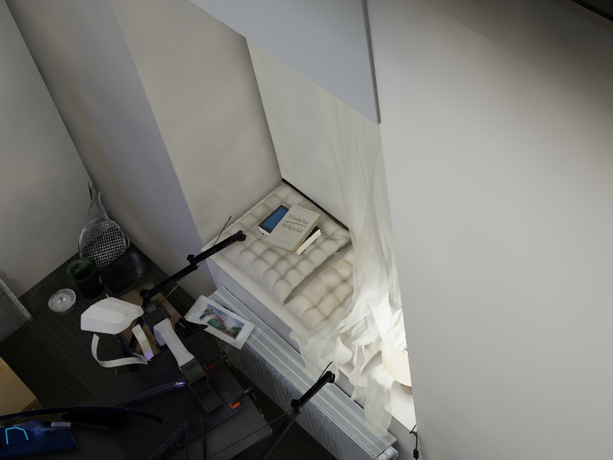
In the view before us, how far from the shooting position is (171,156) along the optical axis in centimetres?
394.0

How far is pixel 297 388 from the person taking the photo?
4.149 m

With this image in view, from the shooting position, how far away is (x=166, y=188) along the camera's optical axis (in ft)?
13.961

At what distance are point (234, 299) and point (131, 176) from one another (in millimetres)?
708

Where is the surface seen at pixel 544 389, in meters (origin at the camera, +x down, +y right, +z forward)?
(0.414, 0.620, 2.716)

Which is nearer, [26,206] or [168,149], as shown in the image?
[168,149]

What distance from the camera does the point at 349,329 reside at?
397.1cm

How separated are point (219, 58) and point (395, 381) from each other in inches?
53.44

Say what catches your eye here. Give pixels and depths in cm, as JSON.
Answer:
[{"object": "thick book", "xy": [290, 238], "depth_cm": 418.6}, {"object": "white picture card", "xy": [227, 320], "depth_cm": 437.9}, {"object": "white visor", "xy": [100, 313], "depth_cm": 376.1}, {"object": "table lamp", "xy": [400, 363], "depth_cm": 359.0}]

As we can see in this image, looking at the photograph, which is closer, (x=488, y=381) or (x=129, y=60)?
(x=488, y=381)

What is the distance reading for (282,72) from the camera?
377.5cm

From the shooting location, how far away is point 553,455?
294.9cm

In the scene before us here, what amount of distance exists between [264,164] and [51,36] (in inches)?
39.26

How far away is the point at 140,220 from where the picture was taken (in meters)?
4.961

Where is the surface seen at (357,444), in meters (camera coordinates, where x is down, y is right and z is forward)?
(0.816, 0.196, 3.973)

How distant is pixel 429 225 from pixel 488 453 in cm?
105.2

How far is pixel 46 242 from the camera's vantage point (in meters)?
5.240
